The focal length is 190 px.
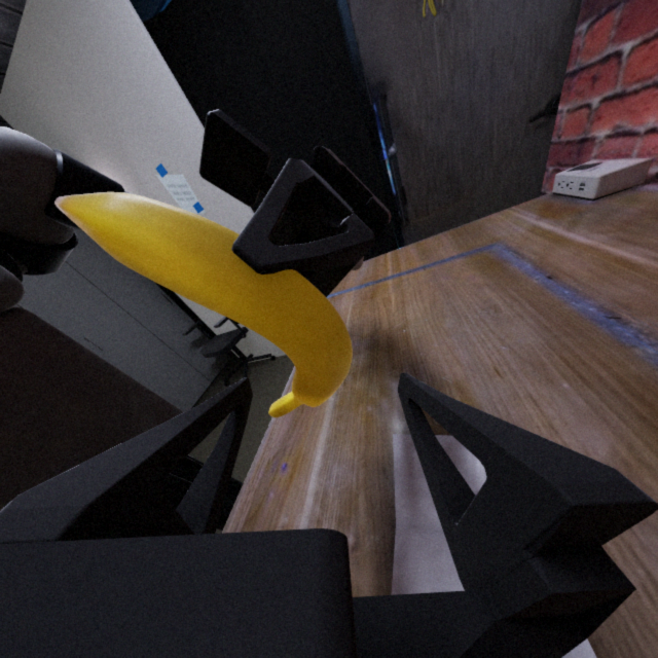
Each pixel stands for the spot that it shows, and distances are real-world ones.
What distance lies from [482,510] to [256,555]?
6.7cm

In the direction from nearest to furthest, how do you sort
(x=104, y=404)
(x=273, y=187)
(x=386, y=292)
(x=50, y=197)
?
(x=273, y=187) < (x=50, y=197) < (x=104, y=404) < (x=386, y=292)

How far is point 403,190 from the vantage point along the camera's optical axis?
4.862 ft

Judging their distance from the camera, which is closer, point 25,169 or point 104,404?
point 25,169

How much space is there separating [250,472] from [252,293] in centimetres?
31.3

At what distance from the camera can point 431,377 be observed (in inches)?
10.73

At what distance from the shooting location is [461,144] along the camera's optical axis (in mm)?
1277

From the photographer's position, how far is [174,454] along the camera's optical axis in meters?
0.06

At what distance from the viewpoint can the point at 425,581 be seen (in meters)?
0.14

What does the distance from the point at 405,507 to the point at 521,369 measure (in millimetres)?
204

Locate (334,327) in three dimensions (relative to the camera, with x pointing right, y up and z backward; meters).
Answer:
(0.003, 0.001, -0.099)

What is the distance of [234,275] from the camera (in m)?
0.07

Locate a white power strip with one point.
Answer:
[573,182]

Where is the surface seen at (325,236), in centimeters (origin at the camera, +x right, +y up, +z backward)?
(-0.2, 5.6, -11.8)

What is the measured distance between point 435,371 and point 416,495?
15.0 centimetres

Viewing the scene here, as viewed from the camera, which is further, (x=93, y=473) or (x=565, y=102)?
(x=565, y=102)

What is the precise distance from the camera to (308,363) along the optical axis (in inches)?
4.04

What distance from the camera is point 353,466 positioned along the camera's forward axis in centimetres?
23.0
